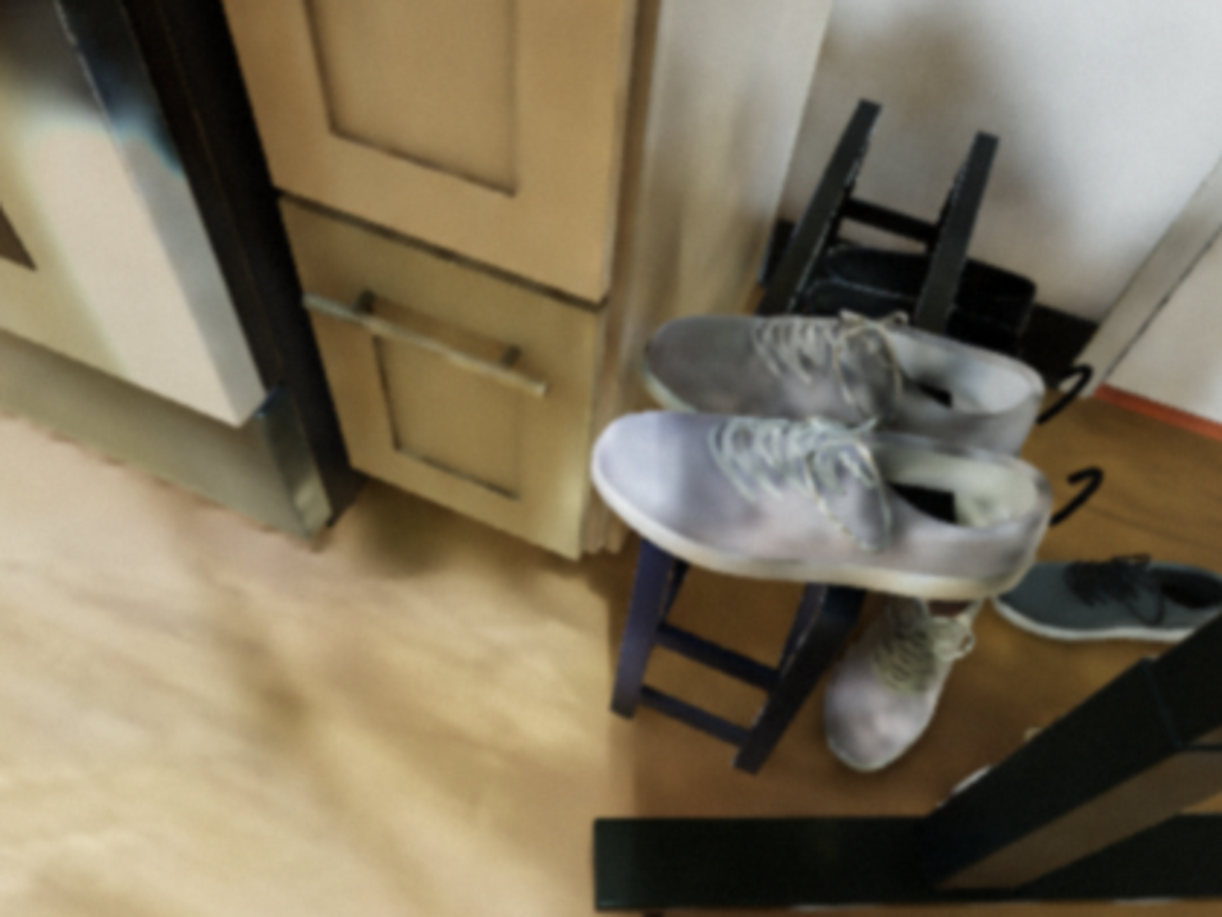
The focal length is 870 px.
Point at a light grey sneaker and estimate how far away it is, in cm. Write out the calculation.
Pixel: (708, 496)
Endpoints: (590, 470), (1055, 526)
Apparent size = sqrt((1055 - 590)**2 + (526 - 470)**2) = 468 px
Real size ~ 29.4 cm
Depth = focal length * real size / apparent size = 870 * 29.4 / 468 = 54.7 cm
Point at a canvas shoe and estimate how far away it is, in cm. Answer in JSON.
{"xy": [915, 650], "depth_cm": 83.9}
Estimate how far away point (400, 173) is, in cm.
53.4
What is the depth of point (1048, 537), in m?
1.01
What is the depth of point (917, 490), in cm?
58.8
